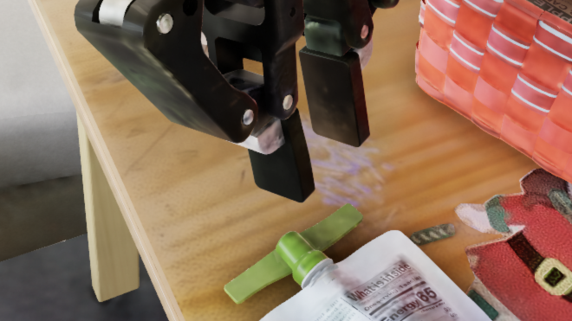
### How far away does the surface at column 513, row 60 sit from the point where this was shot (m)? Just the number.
0.359

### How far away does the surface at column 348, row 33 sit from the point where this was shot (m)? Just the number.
0.300

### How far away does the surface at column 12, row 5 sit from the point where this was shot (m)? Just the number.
1.162

